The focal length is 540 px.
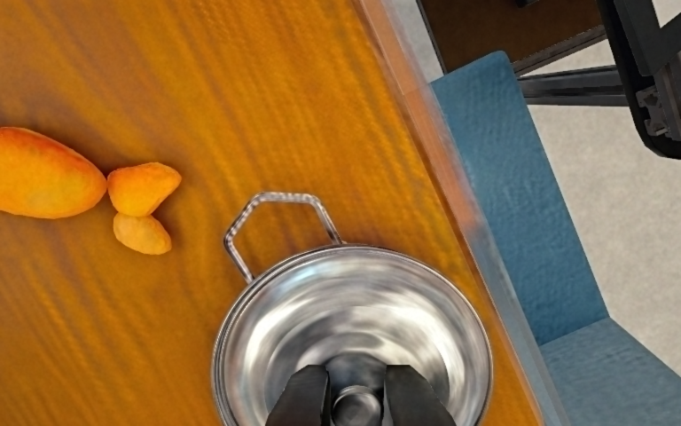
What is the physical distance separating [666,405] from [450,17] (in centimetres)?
51.7

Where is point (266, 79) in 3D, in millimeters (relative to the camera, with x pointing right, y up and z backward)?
(-28, 50, -204)

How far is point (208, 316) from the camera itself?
22.3cm

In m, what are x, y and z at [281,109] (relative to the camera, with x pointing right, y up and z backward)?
(-0.022, 0.039, -0.206)

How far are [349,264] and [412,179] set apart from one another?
5.3 centimetres

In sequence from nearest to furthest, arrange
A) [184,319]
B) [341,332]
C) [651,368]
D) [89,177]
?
[341,332] → [89,177] → [184,319] → [651,368]

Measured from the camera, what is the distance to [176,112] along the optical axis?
20.6 cm

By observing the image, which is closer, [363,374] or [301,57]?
[363,374]

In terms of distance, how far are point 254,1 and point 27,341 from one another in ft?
0.54

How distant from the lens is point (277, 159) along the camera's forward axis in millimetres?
210

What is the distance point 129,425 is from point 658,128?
0.858 ft

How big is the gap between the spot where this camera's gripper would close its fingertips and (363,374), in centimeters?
0.8

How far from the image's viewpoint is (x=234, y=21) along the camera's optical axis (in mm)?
200

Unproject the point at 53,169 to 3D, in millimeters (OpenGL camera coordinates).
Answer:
(-100, 15, -190)

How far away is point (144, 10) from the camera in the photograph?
0.20 metres

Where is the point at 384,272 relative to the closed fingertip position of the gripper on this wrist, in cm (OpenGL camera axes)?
(0.9, 4.1, 0.2)

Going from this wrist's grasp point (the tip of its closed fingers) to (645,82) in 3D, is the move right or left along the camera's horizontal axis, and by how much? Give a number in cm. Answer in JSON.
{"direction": "right", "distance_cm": 12.7}

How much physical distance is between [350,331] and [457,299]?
1.49 inches

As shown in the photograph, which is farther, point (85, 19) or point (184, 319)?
point (184, 319)

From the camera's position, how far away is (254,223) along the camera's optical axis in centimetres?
21.5

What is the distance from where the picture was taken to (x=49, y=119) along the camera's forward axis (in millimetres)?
206

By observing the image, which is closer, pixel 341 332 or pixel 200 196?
pixel 341 332

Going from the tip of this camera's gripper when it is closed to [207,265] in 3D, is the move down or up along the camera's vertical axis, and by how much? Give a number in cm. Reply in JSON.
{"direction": "up", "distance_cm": 3.9}

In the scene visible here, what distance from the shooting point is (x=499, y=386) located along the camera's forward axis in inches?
9.08

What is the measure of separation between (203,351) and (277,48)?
0.13 metres

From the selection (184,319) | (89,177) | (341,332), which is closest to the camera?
(341,332)

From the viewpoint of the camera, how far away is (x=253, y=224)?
0.21 meters
